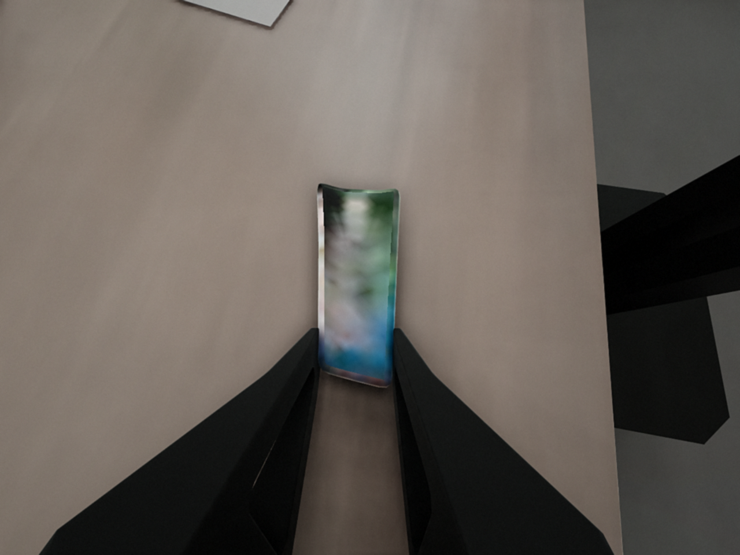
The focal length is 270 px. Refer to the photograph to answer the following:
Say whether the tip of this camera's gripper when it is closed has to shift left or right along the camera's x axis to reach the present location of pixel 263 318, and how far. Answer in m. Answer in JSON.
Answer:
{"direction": "left", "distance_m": 0.044}

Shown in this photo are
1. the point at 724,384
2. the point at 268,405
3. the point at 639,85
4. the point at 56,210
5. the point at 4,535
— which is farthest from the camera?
the point at 639,85

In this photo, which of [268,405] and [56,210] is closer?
[268,405]

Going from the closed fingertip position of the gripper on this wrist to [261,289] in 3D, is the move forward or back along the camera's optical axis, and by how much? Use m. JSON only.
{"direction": "forward", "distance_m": 0.022}

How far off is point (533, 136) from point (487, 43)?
0.08 meters

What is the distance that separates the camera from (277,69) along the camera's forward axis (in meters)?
0.17

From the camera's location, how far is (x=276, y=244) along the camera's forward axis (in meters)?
0.14

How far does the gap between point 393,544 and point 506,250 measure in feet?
0.44

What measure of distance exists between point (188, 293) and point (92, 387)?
54 mm

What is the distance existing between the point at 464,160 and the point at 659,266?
0.48m

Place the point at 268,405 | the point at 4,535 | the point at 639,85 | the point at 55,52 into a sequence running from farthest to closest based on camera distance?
the point at 639,85 → the point at 55,52 → the point at 4,535 → the point at 268,405

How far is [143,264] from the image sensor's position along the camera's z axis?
0.14m

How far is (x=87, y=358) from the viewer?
0.400 feet

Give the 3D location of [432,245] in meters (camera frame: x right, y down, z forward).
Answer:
(0.032, -0.016, 0.137)

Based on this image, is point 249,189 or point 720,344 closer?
point 249,189

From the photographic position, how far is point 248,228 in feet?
0.46

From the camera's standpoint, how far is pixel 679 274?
39.0 cm

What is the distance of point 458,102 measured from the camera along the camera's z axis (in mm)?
164

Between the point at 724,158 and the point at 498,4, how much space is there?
5.147 ft

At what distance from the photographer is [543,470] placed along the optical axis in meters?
0.11

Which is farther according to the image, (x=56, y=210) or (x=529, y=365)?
(x=56, y=210)

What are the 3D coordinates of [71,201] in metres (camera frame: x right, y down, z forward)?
(-0.161, -0.041, 0.145)

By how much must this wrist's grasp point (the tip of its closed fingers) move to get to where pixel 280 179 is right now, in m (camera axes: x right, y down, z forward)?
(-0.044, -0.079, 0.040)

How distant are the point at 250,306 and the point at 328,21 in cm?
20.0

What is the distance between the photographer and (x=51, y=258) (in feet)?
0.45

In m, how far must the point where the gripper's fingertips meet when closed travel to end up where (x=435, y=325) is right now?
0.04

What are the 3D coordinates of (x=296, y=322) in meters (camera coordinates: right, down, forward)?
(-0.034, 0.021, 0.126)
